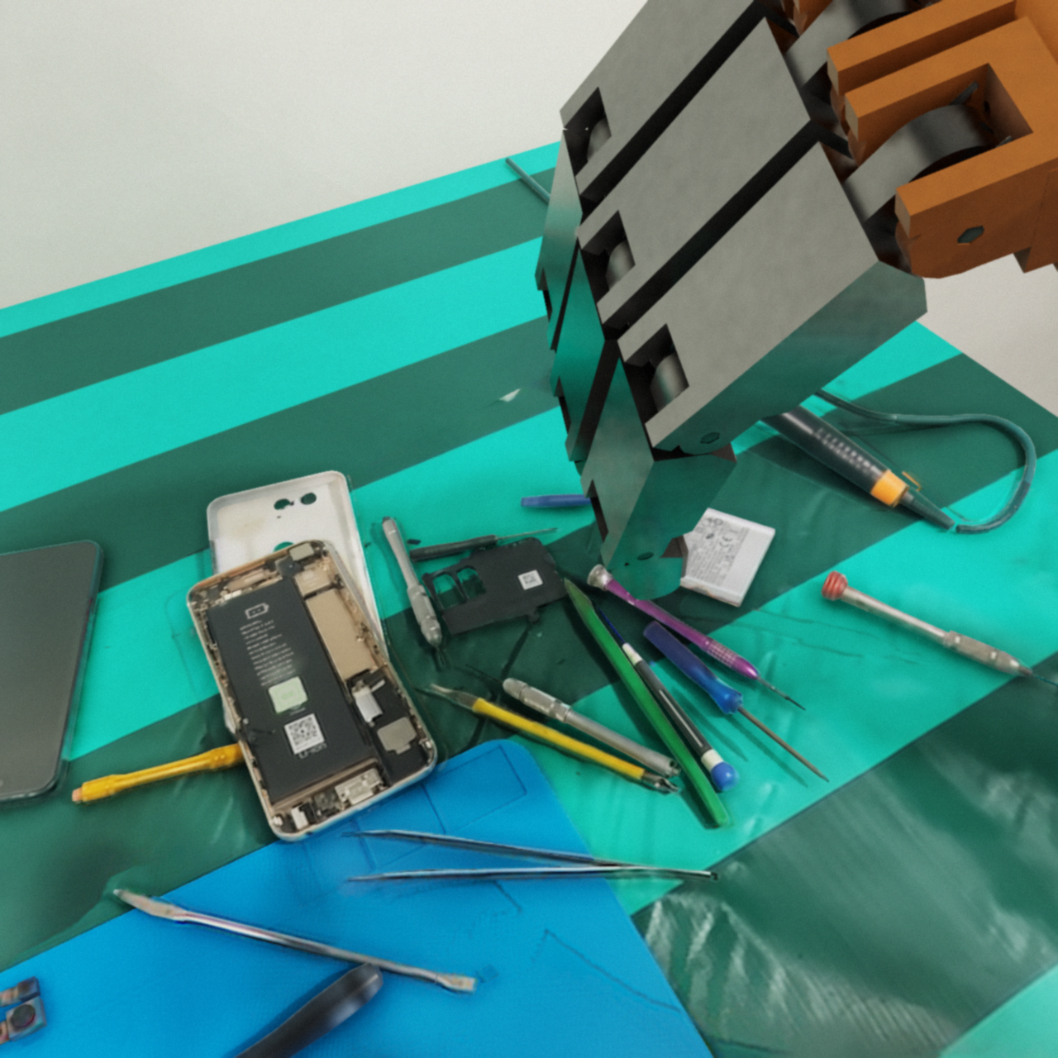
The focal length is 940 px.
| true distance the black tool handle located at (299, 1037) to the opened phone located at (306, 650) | 6.6 inches |
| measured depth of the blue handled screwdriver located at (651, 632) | 17.2 inches |
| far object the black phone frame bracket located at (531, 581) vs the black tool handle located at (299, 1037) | the black phone frame bracket |
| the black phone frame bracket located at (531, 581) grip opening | 2.5 inches |
